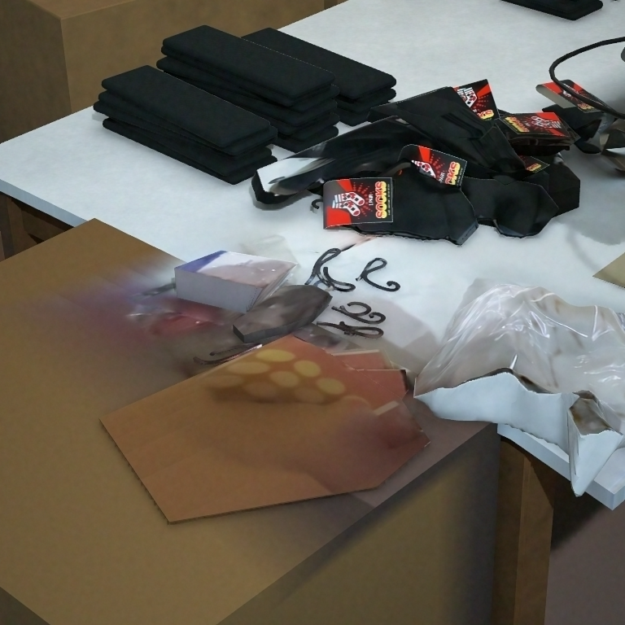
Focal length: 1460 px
which farther the black sock seen at (307, 172) vs the clear plastic bags seen at (552, 372): the black sock
the spot at pixel (443, 500) depth from viewpoint: 4 feet
further back: the spot at pixel (336, 66) or the dotted brown cardboard sheet seen at (201, 433): the spot at pixel (336, 66)
Euclidean distance the clear plastic bags seen at (552, 372) to the dotted brown cardboard sheet seen at (201, 433): 1 foot
the spot at pixel (74, 105) rearward offset from the spot at pixel (518, 415): 5 feet
the spot at pixel (577, 439) distance from lens: 4 feet
the spot at pixel (578, 203) depth from viewpoint: 6 feet
